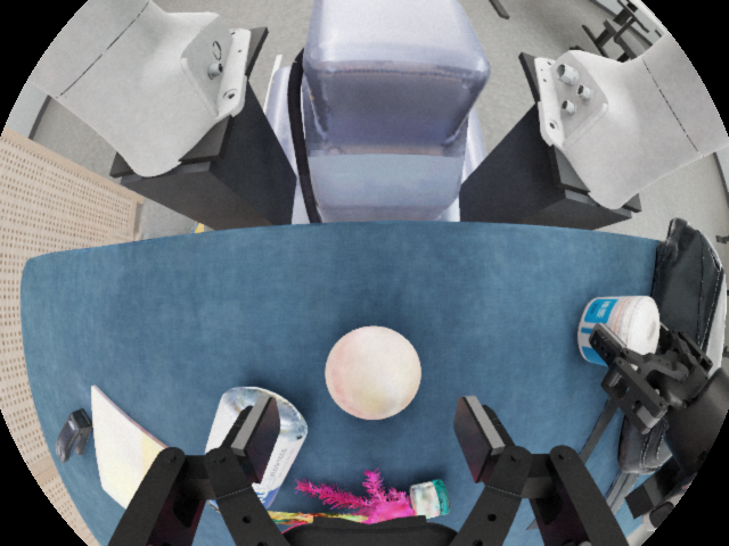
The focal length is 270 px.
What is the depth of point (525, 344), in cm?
20.4
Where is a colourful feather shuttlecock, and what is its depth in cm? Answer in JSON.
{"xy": [434, 494], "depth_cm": 16.4}
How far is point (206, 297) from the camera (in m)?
0.201
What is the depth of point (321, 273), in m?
0.205
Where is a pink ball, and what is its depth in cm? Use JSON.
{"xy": [376, 375], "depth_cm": 14.0}
